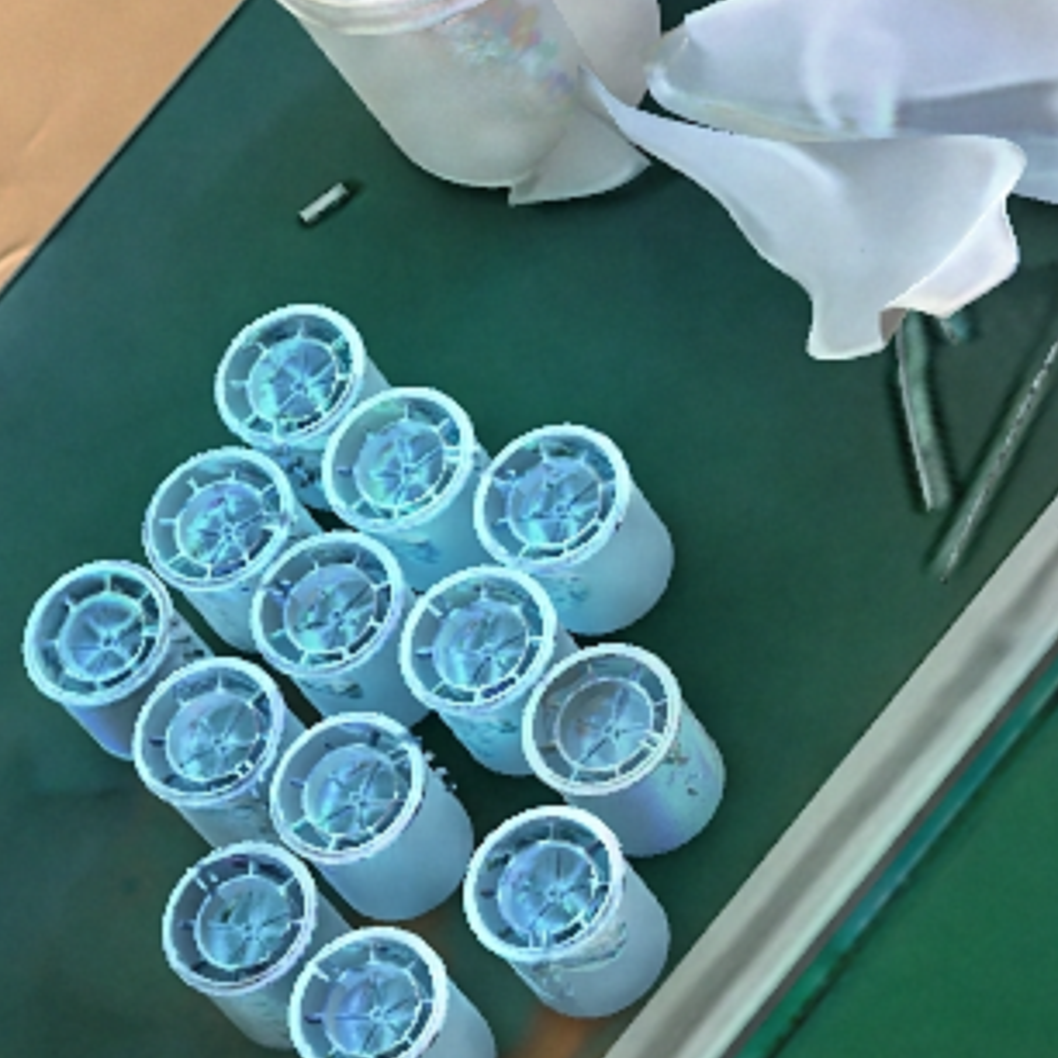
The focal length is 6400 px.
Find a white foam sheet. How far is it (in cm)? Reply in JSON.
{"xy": [810, 63], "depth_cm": 219.2}
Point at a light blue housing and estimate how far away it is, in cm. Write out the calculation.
Pixel: (247, 911)
Edge pixels: (208, 995), (311, 878)
Size in the image = sqrt((311 - 208)^2 + (995 - 878)^2) = 156 px
Real size: about 5.2 cm
Depth = focal length * real size / size in the image = 6400 * 5.2 / 156 = 213.3 cm
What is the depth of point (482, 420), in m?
2.239
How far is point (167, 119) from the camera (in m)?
2.348
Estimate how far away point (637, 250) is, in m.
2.244
